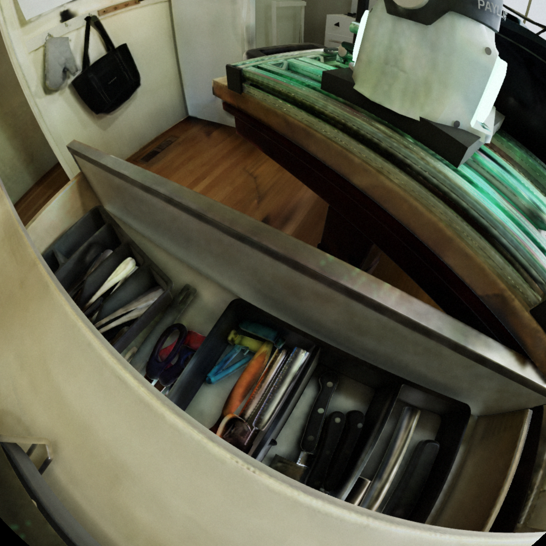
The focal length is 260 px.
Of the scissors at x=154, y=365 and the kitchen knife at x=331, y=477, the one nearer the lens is the kitchen knife.
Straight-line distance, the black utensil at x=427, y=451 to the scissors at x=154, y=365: 35 centimeters.
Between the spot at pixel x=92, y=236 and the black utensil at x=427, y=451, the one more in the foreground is the black utensil at x=427, y=451.
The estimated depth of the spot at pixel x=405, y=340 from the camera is 21 centimeters.
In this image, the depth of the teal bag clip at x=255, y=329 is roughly 31 centimeters.
